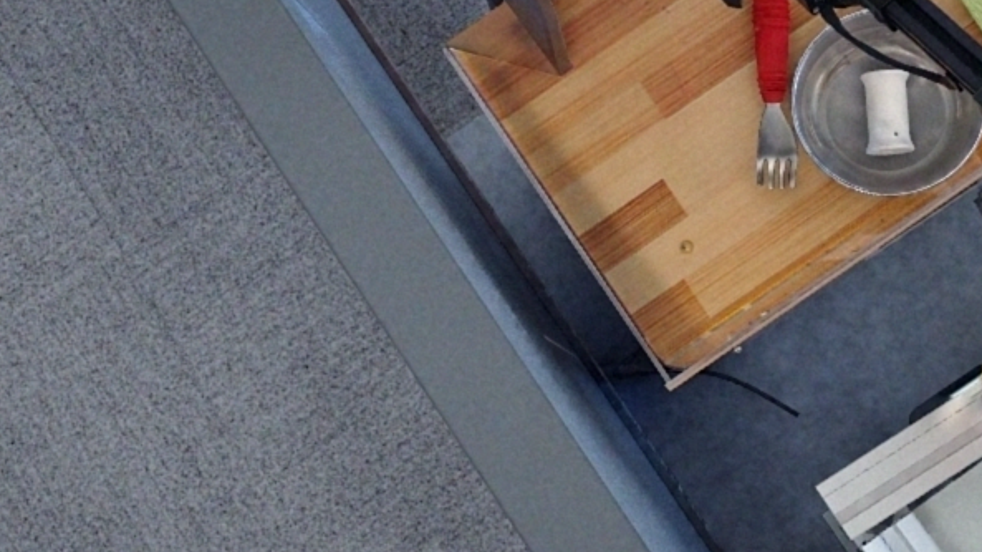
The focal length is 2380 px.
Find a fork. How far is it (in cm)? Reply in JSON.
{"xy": [769, 10], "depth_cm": 153.6}
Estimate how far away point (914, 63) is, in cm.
152.8
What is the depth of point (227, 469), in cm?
214.5
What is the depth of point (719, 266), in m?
1.533
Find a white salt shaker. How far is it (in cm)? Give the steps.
Pixel: (880, 118)
Opposite edges: (884, 69), (890, 154)
Size in pixels = sqrt((890 - 884)^2 + (154 - 69)^2) = 85 px
Real size: about 5.3 cm
Distance from the camera = focal length * real size / size in pixels = 2380 * 5.3 / 85 = 148.4 cm
